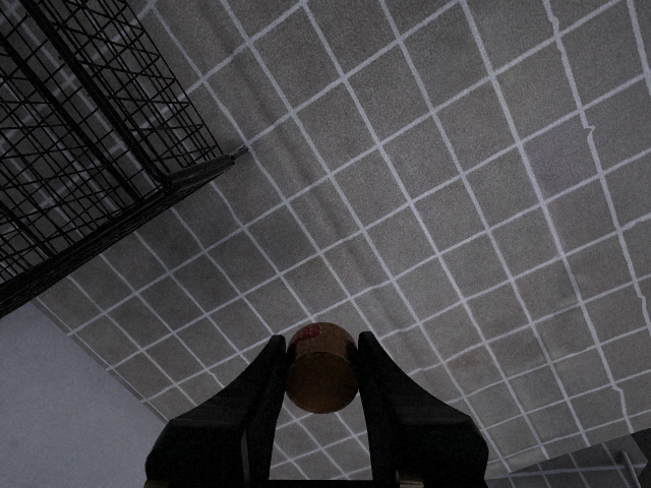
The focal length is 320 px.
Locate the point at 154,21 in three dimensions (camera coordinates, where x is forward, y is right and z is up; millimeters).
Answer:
(197, -105, 136)

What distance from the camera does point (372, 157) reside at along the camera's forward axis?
223 mm

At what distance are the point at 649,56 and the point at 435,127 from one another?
0.415 feet

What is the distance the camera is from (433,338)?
0.27 metres

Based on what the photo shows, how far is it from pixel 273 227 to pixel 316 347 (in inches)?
5.16

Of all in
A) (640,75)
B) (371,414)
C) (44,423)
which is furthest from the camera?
(44,423)

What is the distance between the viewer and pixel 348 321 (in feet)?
0.90

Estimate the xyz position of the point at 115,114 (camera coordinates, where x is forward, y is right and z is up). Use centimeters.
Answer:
(10.7, -7.0, 4.3)

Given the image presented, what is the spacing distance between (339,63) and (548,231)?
189mm

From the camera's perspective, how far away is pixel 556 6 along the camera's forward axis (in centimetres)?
18.5

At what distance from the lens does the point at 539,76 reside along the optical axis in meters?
0.20

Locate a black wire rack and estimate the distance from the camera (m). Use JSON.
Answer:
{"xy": [77, 251], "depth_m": 0.109}

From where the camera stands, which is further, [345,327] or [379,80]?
[345,327]

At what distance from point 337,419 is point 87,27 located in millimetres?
367

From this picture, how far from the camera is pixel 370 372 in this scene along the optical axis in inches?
4.68

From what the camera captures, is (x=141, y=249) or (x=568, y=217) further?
(x=141, y=249)

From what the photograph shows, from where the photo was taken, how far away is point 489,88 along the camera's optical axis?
0.20 meters

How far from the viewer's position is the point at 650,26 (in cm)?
18.6
